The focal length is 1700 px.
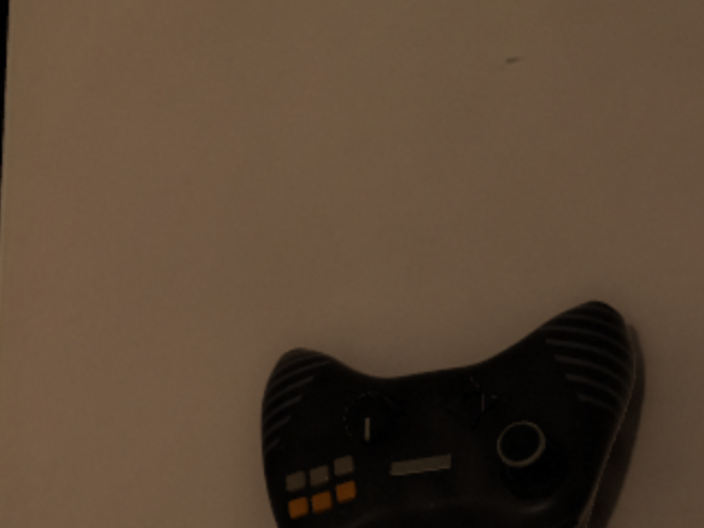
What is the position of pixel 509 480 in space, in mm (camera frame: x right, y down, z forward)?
(58, 80, 620)

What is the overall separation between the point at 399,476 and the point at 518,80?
223mm

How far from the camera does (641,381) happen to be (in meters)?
0.67

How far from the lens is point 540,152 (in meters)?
0.75

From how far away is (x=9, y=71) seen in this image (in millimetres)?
901

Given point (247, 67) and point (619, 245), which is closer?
point (619, 245)

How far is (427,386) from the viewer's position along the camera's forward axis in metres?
0.66

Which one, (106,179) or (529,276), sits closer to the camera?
(529,276)

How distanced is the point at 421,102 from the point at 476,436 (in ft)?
0.69

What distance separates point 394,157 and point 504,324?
111 mm

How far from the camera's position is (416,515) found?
632mm

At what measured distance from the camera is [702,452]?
0.65 meters

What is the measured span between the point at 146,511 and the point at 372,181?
0.18 m

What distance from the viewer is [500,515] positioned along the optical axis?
2.033 feet

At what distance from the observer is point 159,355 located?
768 mm

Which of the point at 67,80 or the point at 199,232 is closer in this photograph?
the point at 199,232

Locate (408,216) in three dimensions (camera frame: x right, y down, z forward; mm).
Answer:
(25, -21, 759)

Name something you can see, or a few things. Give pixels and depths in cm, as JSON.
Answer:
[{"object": "black game controller", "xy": [346, 513], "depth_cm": 64.1}]
